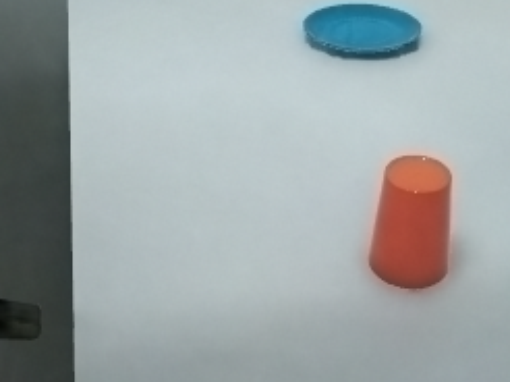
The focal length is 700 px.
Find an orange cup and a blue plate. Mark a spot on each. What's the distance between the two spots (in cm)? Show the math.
Orange cup: pixel (397, 235), depth: about 32.4 cm
Blue plate: pixel (394, 34), depth: about 58.7 cm
Gap across the image: about 13.6 cm
Depth gap = 58.7 - 32.4 = 26.3 cm
Total distance = sqrt(gap across the image^2 + depth gap^2) = sqrt(13.6^2 + 26.3^2) = 29.6 cm
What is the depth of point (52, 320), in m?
0.99
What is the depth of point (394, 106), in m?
0.49
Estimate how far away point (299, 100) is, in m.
0.49
